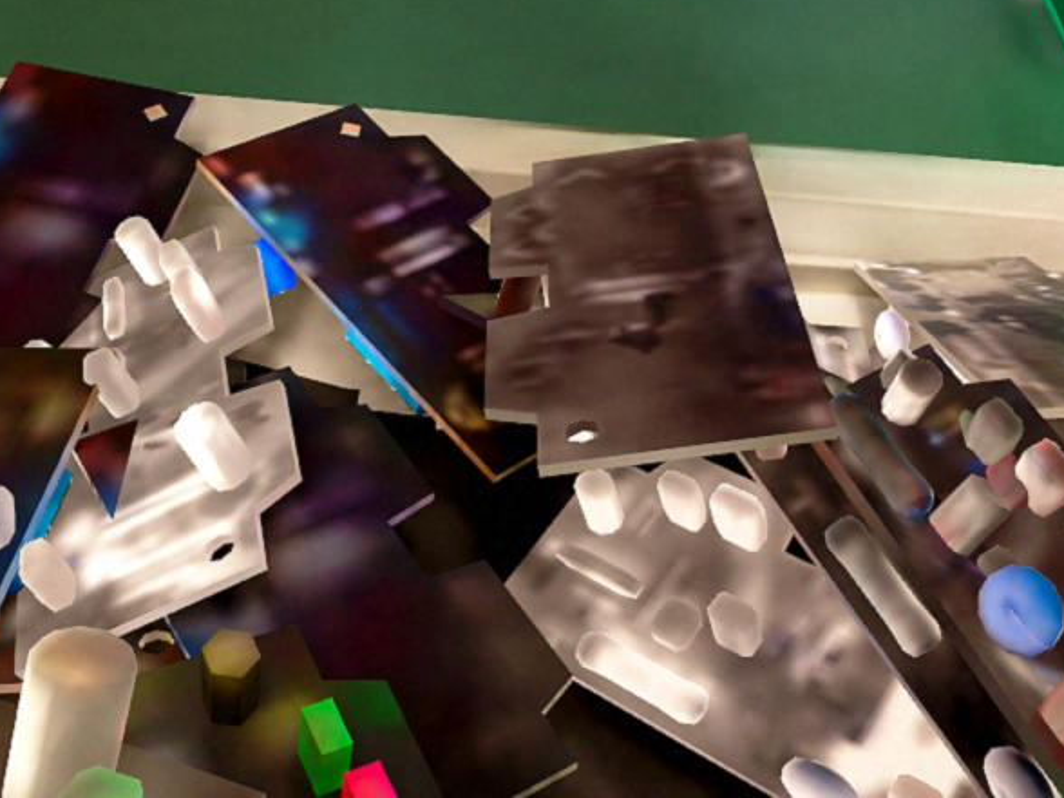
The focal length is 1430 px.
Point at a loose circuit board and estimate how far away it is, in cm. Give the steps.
Position in the image: (708, 294)
Edges: (486, 334), (794, 291)
Size in the image = sqrt((794 - 486)^2 + (334 - 291)^2) = 311 px
Physical size: about 4.0 cm
Distance from the camera = focal length * physical size / size in the image = 1430 * 4.0 / 311 = 18.4 cm
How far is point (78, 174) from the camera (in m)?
0.241
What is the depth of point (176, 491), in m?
0.189
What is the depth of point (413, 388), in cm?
21.7
